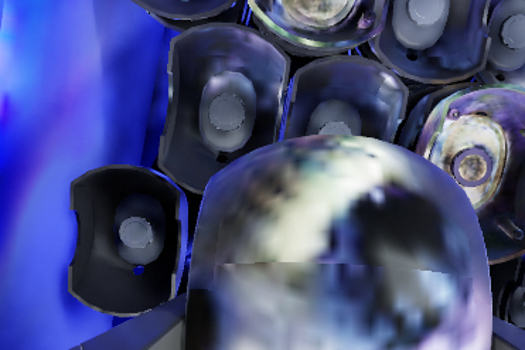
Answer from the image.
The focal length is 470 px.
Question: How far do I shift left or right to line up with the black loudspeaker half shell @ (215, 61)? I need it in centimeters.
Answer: 5.0 cm to the left

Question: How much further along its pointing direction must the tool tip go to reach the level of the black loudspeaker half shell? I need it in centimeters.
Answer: 16.3 cm

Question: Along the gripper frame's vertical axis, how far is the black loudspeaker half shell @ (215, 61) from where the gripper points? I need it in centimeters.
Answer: 6.3 cm up

